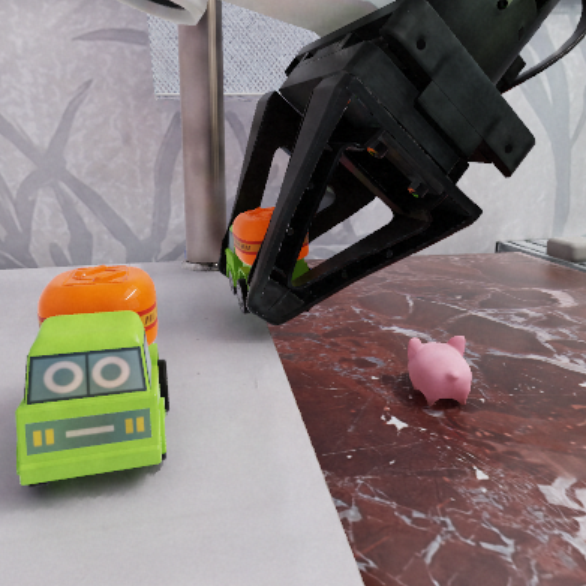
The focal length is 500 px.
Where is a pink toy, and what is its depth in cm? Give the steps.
Pixel: (438, 379)
Edge pixels: (409, 372), (470, 369)
Span in pixels = √((470 - 409)² + (372 - 369)²) = 61 px
Real span ≈ 3.2 cm
Depth = focal length · real span / span in pixels = 500 · 3.2 / 61 = 26.2 cm
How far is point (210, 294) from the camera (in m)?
0.23
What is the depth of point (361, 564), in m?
0.16
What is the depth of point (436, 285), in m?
0.50
